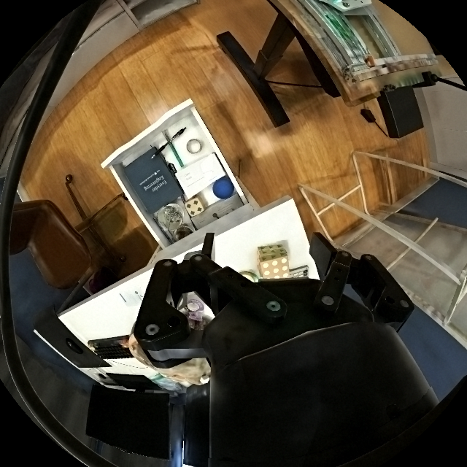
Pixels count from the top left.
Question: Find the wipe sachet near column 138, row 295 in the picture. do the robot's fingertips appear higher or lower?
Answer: Higher

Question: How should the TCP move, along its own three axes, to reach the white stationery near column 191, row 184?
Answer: Left by 14.5 cm, down by 2.5 cm and forward by 41.3 cm

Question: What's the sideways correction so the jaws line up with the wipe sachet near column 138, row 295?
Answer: Left by 27.5 cm

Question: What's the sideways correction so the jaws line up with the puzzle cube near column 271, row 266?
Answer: Right by 5.1 cm

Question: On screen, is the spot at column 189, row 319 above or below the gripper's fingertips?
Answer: Below

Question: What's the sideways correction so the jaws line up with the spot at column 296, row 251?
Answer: Right by 12.2 cm

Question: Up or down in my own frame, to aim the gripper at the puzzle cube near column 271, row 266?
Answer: Down

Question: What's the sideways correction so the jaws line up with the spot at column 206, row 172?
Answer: Left by 9.7 cm

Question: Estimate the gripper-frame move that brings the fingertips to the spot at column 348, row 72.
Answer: Right by 21.4 cm, up by 27.4 cm and forward by 19.7 cm

